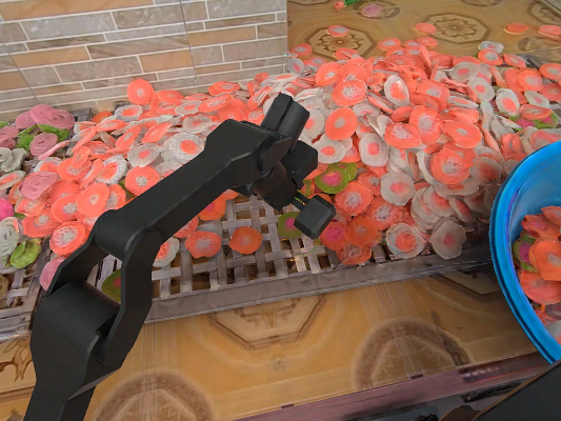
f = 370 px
Input: What's farther from the viewpoint: the white cracker near (400, 97) or the surface at (486, 293)?
Output: The white cracker near (400, 97).
Input: Are the camera and the surface at (482, 0) separated by more than 0.9 metres? Write 1 for yes and 0 for no.
Output: 1
Input: The coral cracker near (469, 138) — depth (meters)?
Output: Approximately 0.699 metres.
Input: Distance of the surface at (482, 32) from the lens (meters)?
Output: Approximately 1.220 metres.
